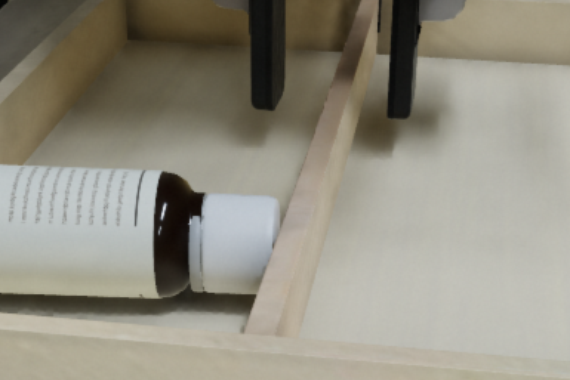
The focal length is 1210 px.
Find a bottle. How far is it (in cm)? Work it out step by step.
Location: (147, 237)
Endpoints: (50, 293), (55, 167)
Apparent span = √((55 - 50)² + (293 - 167)²) = 126 px
Physical span ≈ 2.7 cm
Distance from the camera = focal length × physical span / apparent span = 1210 × 2.7 / 126 = 25.9 cm
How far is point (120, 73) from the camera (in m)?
0.406
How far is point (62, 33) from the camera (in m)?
0.368
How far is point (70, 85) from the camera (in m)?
0.373
